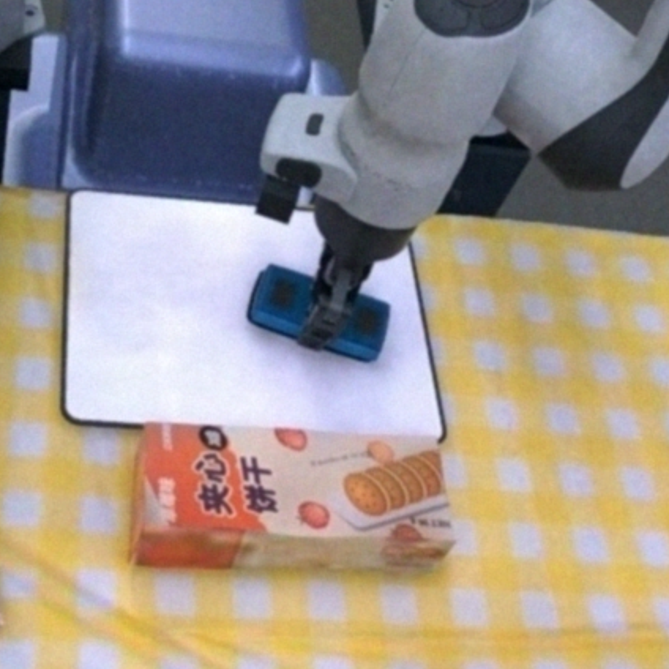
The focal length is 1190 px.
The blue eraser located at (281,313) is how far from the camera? 0.947 m
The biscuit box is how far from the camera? 0.828 m
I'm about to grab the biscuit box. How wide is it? 0.096 m
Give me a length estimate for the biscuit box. 0.225 m
